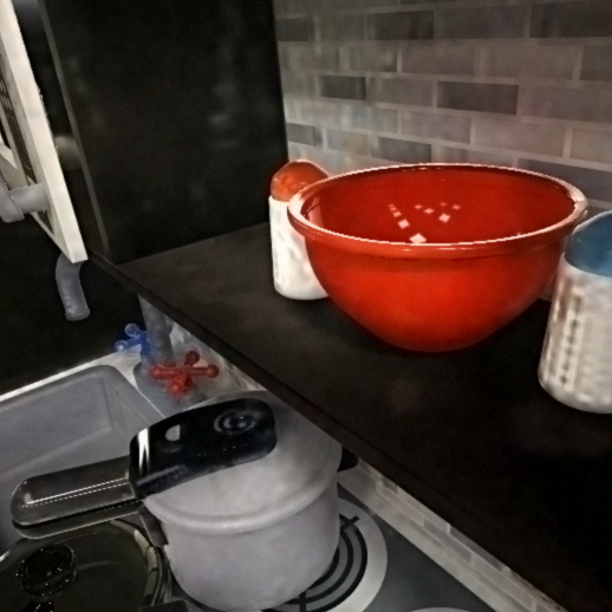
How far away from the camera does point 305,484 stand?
324 mm

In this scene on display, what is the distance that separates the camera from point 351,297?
19.4 cm

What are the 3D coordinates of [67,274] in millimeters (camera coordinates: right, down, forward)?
(-203, -27, 506)

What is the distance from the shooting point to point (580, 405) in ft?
0.568

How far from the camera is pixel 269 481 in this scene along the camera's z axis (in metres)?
0.325

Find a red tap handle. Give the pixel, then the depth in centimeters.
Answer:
[174, 389], 47.7 centimeters

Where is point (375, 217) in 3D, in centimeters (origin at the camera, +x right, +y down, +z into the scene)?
(3.2, -4.0, 26.0)

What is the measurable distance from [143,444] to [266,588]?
114 millimetres

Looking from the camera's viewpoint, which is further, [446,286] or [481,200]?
[481,200]

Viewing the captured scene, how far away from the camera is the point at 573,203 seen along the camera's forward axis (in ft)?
0.640

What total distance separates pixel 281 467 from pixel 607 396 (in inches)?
8.19

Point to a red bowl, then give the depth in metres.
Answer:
(437, 247), 0.164 metres

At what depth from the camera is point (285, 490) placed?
0.320m

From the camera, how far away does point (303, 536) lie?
33.3 centimetres

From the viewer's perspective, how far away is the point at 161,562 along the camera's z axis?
35.3 cm

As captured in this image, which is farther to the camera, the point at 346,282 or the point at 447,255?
the point at 346,282

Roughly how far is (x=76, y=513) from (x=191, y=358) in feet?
0.647

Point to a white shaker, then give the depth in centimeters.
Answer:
(600, 376), 16.7 centimeters

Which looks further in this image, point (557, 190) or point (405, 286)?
point (557, 190)
